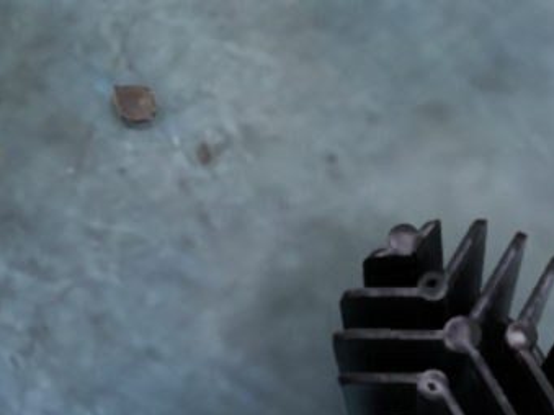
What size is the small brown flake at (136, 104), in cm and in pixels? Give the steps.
Real size ≈ 1.1 cm
Endpoints: (116, 104), (158, 104)
Apparent size = 158 − 116 = 42 px
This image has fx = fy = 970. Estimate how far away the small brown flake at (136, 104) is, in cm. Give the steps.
Distance from the camera = focal length × real size / apparent size = 970 × 1.1 / 42 = 25.4 cm
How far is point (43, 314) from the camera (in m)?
0.243
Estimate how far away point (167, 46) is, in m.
0.266
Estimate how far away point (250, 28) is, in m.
0.267
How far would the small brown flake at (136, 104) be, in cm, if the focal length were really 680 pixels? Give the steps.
Distance from the camera = focal length × real size / apparent size = 680 × 1.1 / 42 = 17.8 cm
